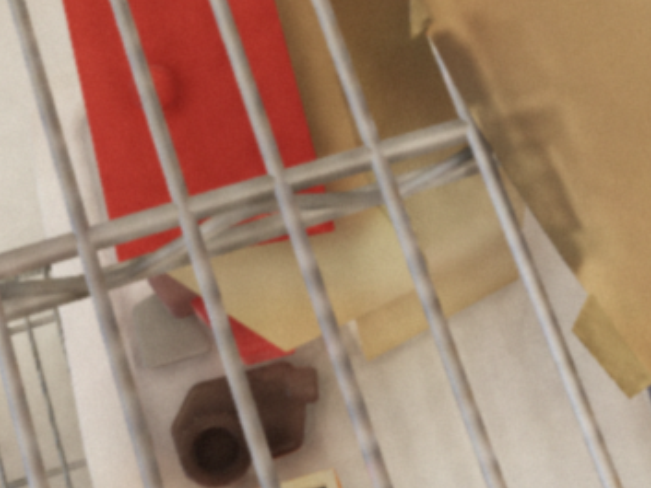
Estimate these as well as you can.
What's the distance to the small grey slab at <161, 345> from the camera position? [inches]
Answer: 27 inches
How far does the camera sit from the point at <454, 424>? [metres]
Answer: 0.66 metres
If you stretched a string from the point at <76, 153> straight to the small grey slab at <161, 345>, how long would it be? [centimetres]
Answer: 12 centimetres
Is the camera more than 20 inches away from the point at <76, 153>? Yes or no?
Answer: Yes
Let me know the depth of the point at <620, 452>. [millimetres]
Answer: 646 millimetres
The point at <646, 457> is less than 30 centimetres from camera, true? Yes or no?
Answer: No
